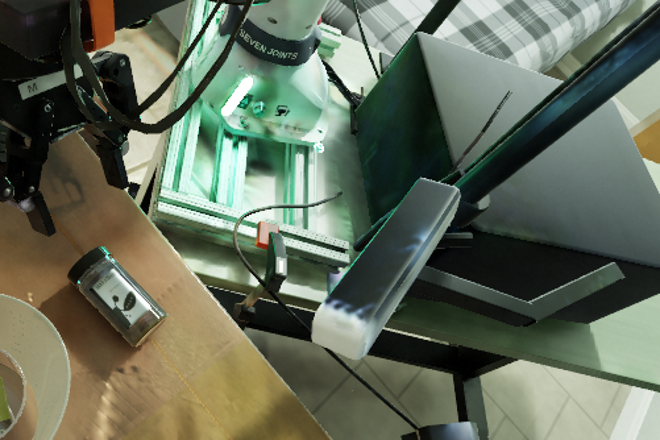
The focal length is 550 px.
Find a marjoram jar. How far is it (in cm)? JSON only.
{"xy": [132, 312], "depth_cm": 49.0}
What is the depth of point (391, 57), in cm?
110.0
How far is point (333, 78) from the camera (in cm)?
94.1
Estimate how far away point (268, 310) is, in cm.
149.4
